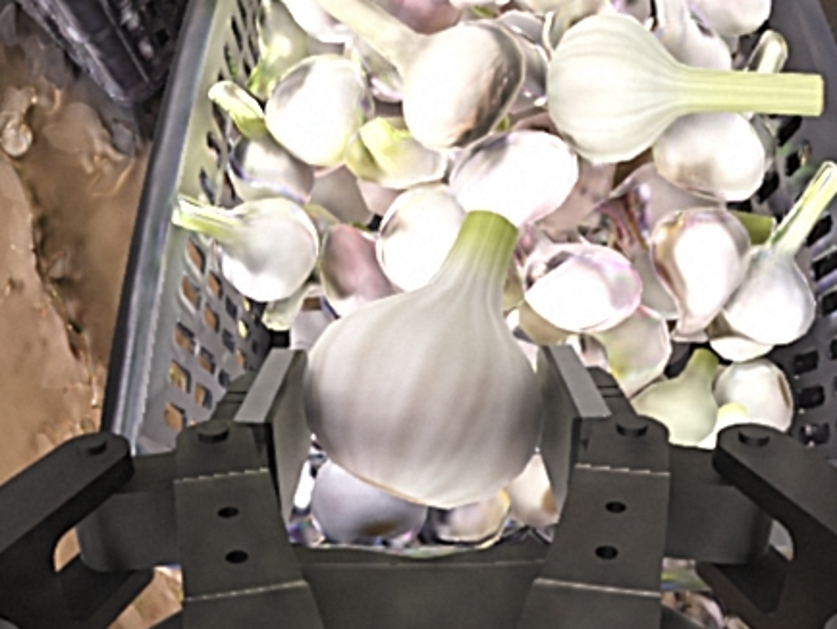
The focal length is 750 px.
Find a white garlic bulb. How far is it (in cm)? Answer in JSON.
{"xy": [427, 384], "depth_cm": 12.4}
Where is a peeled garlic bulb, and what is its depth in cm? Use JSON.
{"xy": [593, 89], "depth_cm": 26.5}
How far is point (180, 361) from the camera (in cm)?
28.3
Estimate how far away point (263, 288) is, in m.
0.304
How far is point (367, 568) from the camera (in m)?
0.079
